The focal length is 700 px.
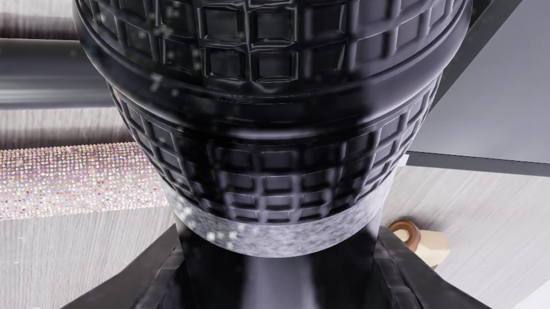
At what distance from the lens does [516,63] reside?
0.309 metres

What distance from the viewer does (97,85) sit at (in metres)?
0.322

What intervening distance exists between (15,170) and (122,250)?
15.8cm

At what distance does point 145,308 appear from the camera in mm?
95

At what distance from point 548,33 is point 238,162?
257mm

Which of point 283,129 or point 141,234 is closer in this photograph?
point 283,129

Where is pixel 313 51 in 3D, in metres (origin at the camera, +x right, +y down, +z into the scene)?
(0.003, -0.009, 0.063)

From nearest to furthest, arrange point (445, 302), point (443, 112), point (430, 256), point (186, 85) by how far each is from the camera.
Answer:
point (186, 85) → point (445, 302) → point (443, 112) → point (430, 256)

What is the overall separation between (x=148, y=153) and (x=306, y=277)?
3.3cm

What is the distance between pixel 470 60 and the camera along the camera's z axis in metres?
0.301

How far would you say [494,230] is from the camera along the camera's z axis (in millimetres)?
607

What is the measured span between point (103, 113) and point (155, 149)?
1.045 ft

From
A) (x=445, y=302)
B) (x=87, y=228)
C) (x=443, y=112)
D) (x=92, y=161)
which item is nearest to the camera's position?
(x=445, y=302)

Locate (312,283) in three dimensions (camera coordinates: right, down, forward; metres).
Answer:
(0.006, 0.019, 0.104)

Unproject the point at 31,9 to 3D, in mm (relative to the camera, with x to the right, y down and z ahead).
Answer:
(-112, -67, 320)

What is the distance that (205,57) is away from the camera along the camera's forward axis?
0.208ft

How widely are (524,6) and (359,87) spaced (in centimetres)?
23.8

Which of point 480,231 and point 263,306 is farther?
point 480,231

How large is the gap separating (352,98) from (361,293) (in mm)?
63

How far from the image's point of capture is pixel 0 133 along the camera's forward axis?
1.262ft

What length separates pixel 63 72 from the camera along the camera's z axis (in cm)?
31.5

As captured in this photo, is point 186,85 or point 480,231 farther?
point 480,231

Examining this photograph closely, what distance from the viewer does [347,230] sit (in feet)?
0.313
